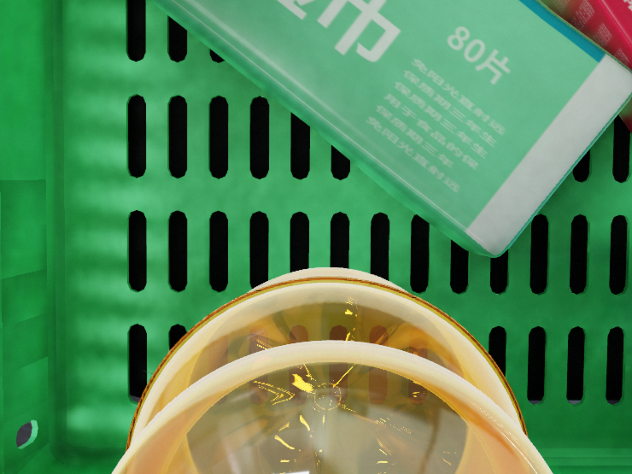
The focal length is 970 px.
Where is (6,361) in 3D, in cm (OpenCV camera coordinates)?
(-8.0, 3.2, 25.6)

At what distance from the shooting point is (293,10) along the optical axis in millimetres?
237

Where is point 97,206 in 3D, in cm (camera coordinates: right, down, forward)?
(-6.3, -0.9, 28.1)

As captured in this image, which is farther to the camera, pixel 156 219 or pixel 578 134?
pixel 156 219

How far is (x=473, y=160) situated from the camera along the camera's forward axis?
0.239 meters

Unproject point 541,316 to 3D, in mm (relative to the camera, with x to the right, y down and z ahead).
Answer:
(66, 23, 282)

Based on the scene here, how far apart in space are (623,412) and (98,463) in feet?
0.506

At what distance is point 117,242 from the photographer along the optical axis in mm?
282

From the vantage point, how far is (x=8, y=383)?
25.7 cm

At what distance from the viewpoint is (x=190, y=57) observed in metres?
0.278

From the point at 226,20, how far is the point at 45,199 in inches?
3.14

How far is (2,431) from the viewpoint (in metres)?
0.254

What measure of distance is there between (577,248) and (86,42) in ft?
0.505

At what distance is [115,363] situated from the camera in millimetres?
284

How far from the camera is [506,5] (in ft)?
0.776

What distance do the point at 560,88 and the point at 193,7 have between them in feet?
0.302

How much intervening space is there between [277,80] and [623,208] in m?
0.111

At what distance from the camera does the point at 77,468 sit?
0.281 m

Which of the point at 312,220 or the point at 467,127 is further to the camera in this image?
the point at 312,220

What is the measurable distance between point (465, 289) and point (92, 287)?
4.27 inches

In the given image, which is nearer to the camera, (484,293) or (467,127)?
(467,127)
